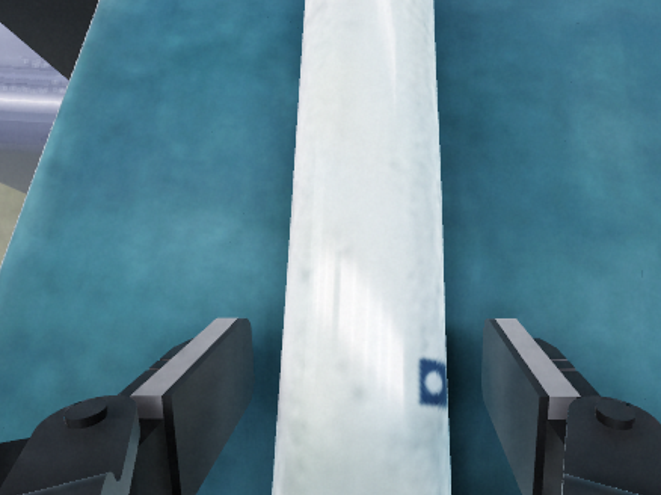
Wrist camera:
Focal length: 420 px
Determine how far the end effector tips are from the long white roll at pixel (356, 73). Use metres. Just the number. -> 0.069
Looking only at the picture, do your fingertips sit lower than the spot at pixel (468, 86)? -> yes
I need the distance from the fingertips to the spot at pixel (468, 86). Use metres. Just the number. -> 0.096
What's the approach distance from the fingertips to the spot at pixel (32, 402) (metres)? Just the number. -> 0.010
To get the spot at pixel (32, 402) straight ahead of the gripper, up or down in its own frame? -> down
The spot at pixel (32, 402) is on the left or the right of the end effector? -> left
